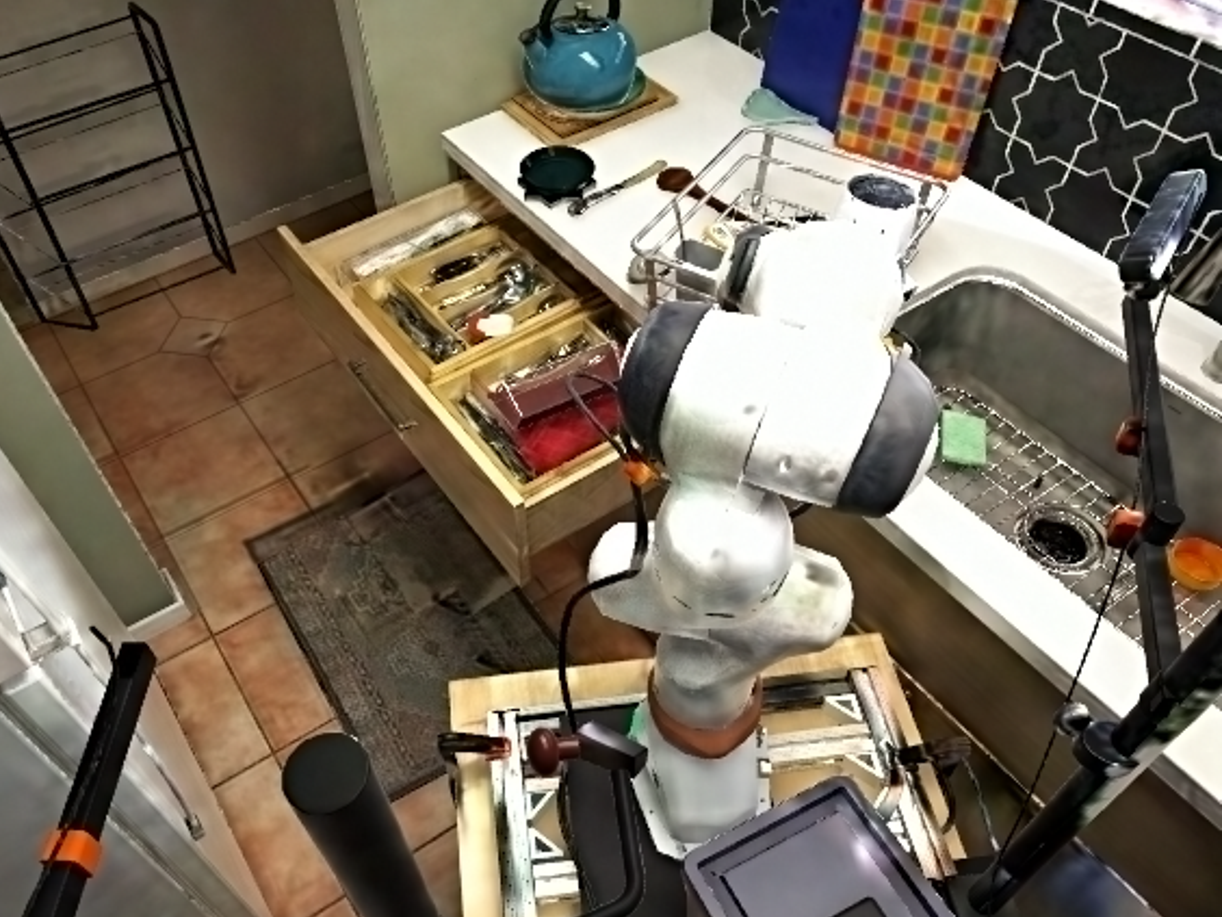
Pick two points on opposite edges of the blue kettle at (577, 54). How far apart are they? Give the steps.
Actual size ≈ 20.4 cm
Edges: (522, 54), (636, 54)
Size in the image = 636 − 522 = 114 px
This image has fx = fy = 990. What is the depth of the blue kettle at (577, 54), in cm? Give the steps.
Distance from the camera = focal length × actual size ÷ size in the image = 990 × 20.4 ÷ 114 = 177.2 cm
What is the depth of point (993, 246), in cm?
156.5
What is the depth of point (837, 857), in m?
0.95
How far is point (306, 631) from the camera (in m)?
2.27
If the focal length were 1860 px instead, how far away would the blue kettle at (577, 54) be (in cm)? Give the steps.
Distance from the camera = focal length × actual size ÷ size in the image = 1860 × 20.4 ÷ 114 = 332.8 cm
